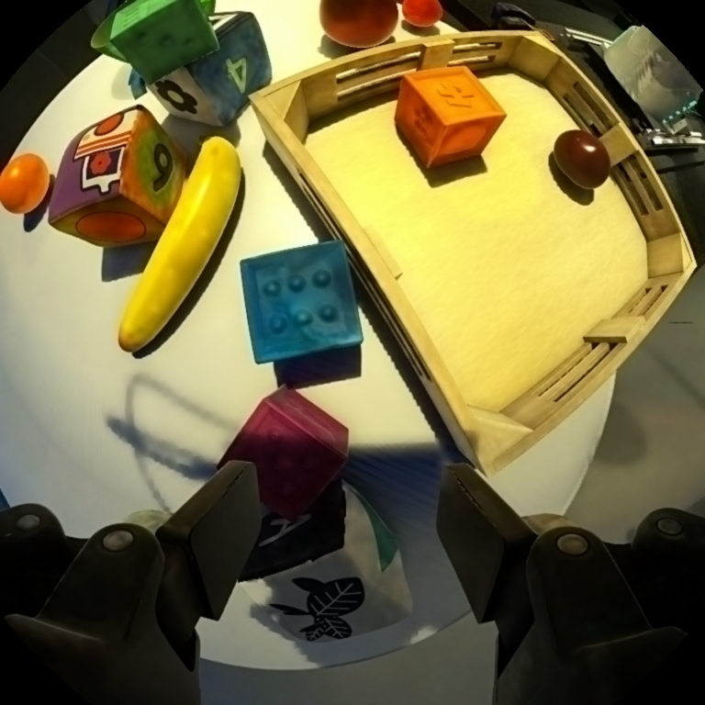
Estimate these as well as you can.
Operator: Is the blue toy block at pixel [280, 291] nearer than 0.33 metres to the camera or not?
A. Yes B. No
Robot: A.
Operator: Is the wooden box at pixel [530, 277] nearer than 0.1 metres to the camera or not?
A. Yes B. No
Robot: B.
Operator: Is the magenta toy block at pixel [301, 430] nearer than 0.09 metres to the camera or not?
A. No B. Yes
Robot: A.
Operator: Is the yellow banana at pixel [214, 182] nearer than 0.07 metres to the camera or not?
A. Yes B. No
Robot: B.
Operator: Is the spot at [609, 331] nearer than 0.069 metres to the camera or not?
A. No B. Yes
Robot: A.
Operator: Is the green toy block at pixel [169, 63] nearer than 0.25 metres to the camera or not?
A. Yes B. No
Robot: A.
